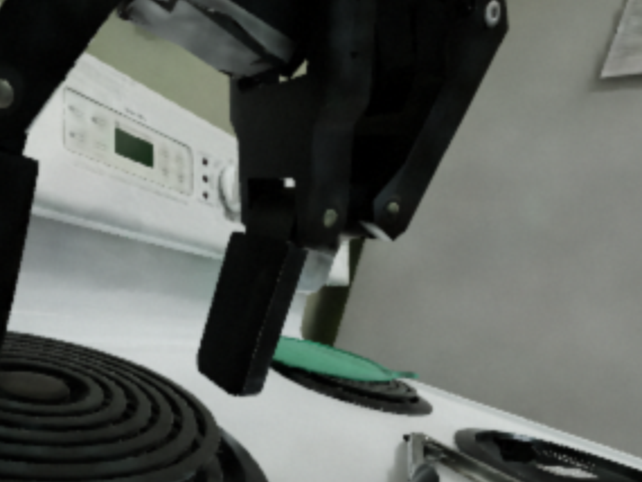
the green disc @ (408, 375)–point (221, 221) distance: 29.5 centimeters.
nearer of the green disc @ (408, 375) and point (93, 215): Point (93, 215).
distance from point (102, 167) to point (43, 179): 5.7 centimeters.
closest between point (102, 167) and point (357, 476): Point (357, 476).
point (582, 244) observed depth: 84.0 centimeters.
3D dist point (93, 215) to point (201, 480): 22.6 centimeters.
